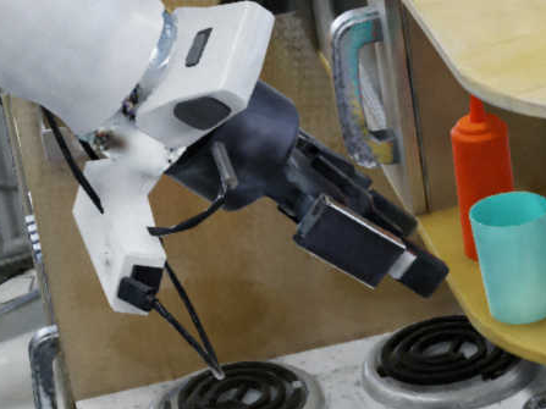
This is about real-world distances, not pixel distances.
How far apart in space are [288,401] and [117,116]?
59.7cm

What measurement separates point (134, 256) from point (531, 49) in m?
0.253

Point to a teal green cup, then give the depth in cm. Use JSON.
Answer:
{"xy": [512, 222], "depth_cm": 175.5}

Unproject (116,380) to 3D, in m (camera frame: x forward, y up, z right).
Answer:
(2.256, -0.134, -0.119)

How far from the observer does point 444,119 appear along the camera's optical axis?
187.2 cm

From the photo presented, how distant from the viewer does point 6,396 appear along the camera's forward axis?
3487mm

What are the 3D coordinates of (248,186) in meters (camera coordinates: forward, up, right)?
(1.649, 0.010, -0.014)

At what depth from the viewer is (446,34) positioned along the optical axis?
1.695 metres

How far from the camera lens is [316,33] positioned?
2.173 meters

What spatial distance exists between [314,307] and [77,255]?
0.621ft

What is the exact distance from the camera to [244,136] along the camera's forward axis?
1.637 metres

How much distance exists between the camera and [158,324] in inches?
88.33

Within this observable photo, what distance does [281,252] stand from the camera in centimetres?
223.9

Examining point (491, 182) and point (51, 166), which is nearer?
point (491, 182)

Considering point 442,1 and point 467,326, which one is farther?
point 467,326

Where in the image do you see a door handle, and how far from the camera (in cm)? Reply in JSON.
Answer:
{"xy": [378, 51], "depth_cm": 190.0}

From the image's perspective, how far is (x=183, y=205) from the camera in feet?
7.246

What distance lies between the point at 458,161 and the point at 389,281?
1.576 feet

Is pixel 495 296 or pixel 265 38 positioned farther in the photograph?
pixel 495 296
